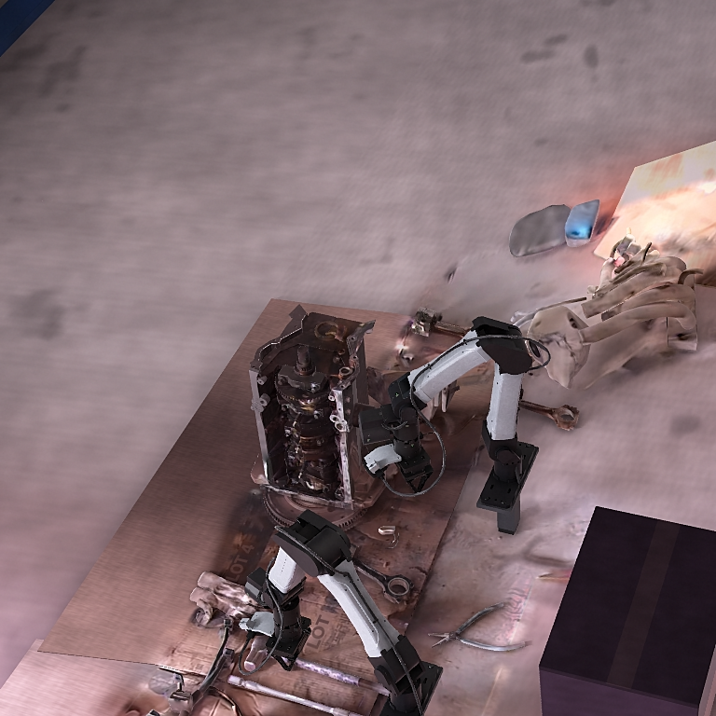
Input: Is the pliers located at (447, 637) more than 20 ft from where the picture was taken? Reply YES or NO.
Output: NO
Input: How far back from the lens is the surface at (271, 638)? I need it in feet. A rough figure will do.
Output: 12 ft
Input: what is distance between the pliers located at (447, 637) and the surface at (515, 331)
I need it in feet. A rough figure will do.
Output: 2 ft
